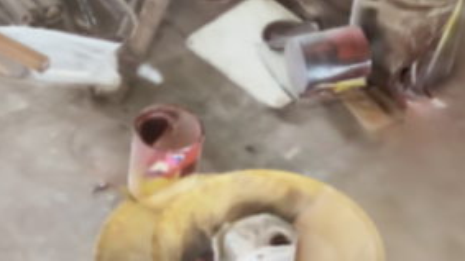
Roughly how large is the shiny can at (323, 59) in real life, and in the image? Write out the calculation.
Real size ≈ 15.5 cm
Opposite edges: (286, 67), (369, 50)
Apparent size = √((369 − 286)² + (67 − 50)²) = 85 px
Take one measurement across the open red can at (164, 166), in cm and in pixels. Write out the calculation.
Real size ≈ 18.1 cm
Opposite edges: (160, 210), (171, 103)
Apparent size = √((171 − 160)² + (210 − 103)²) = 108 px
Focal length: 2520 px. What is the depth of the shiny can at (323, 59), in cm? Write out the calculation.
Depth = focal length × real size ÷ apparent size = 2520 × 15.5 ÷ 85 = 459.5 cm
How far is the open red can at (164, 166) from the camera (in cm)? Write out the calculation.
Depth = focal length × real size ÷ apparent size = 2520 × 18.1 ÷ 108 = 422.3 cm
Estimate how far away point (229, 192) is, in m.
4.199
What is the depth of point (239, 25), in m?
4.639
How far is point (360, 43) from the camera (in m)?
4.493
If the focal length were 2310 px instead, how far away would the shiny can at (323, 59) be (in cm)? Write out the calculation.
Depth = focal length × real size ÷ apparent size = 2310 × 15.5 ÷ 85 = 421.2 cm
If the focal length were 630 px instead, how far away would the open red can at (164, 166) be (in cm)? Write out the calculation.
Depth = focal length × real size ÷ apparent size = 630 × 18.1 ÷ 108 = 105.6 cm
